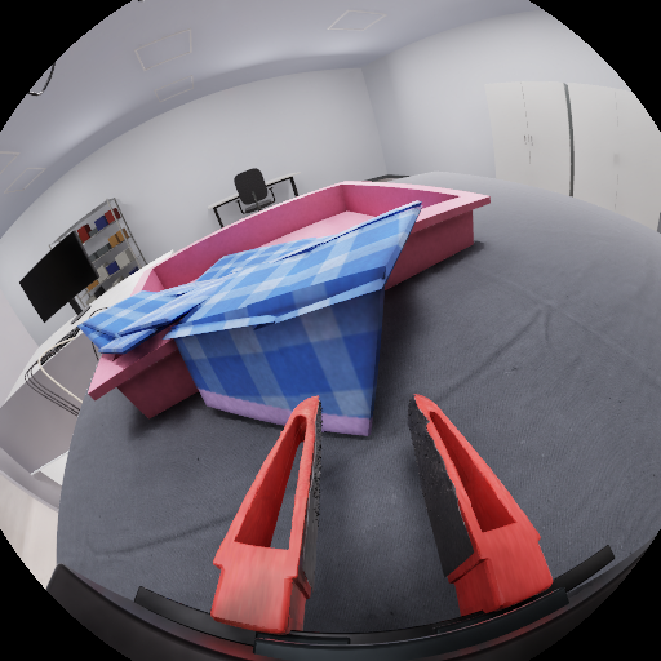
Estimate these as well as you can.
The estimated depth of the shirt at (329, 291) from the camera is 9 centimeters.
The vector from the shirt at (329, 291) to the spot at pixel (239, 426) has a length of 11 centimeters.
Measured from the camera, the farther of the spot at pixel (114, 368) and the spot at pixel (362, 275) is the spot at pixel (114, 368).
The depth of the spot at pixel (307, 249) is 17 centimeters.
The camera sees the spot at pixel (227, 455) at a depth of 13 centimeters.
